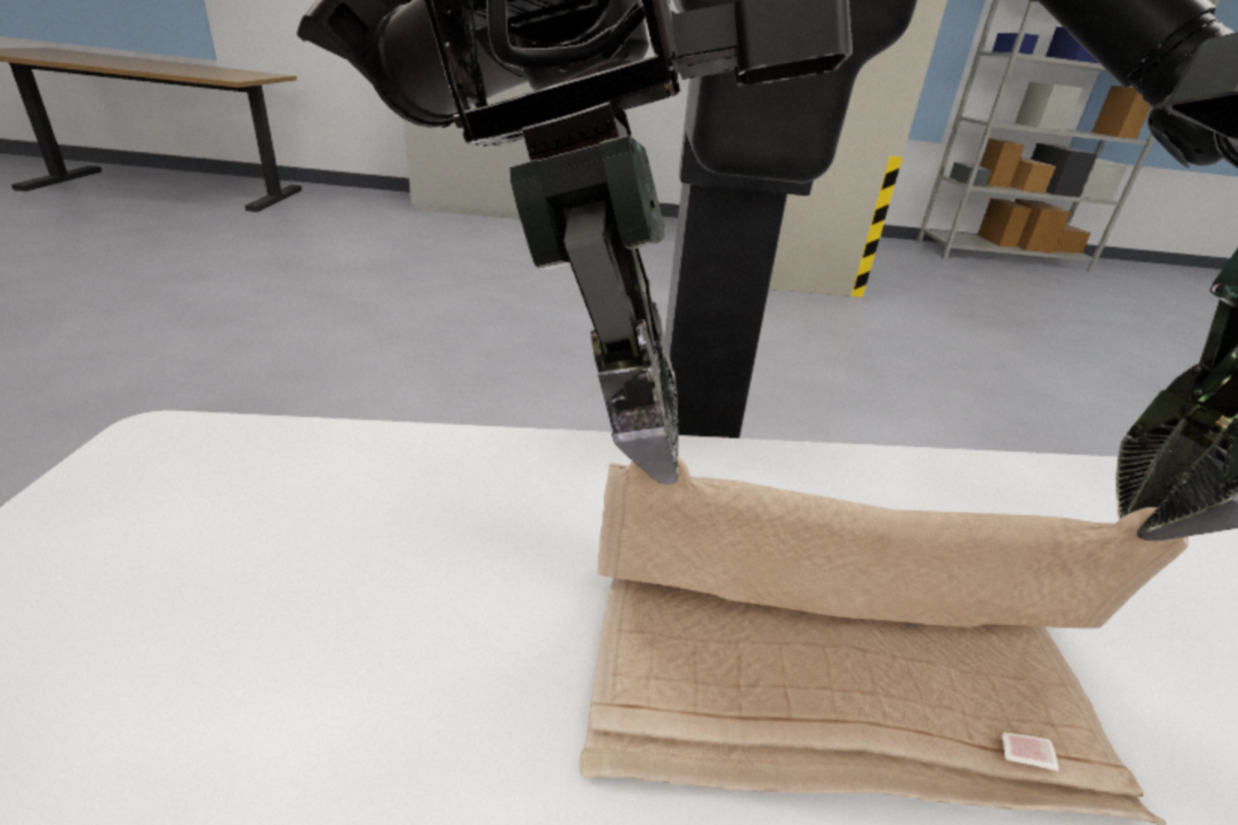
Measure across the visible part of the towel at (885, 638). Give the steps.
Real span ≈ 15.9 cm
Edge pixels: (873, 791), (896, 509)
Span in the image = √((896 - 873)² + (791 - 509)²) = 283 px
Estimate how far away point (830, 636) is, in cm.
43.2
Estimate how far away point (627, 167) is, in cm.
26.3
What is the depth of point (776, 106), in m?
0.714
